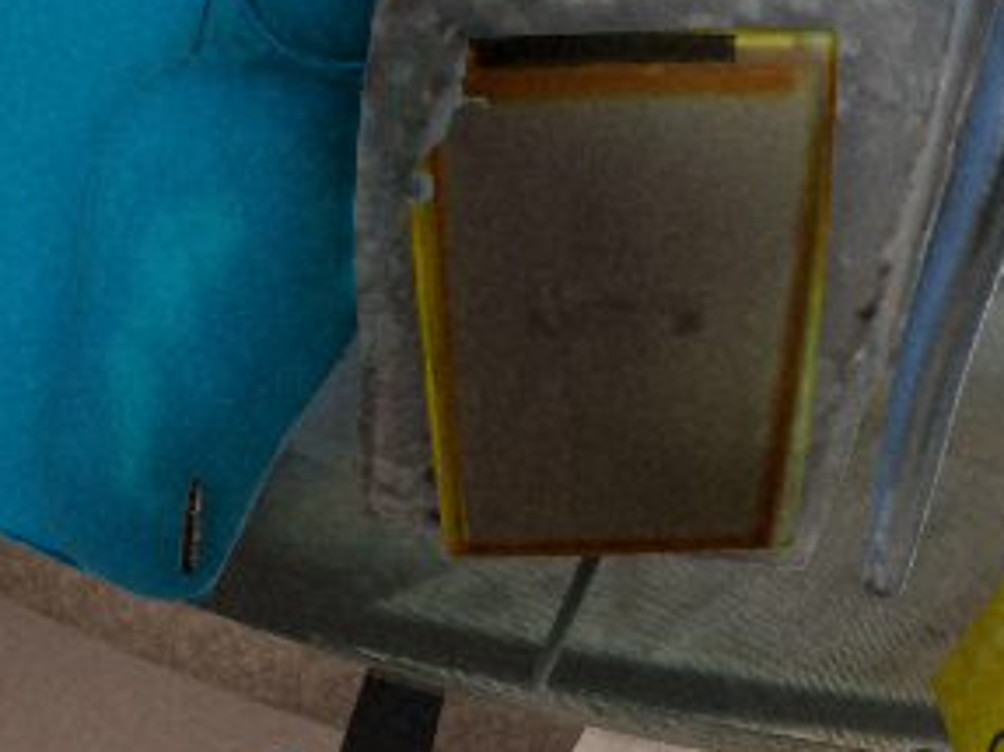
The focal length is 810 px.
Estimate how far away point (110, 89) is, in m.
0.117
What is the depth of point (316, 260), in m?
0.122
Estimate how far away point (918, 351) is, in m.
0.129
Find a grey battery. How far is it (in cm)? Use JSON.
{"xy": [634, 183], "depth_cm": 11.5}
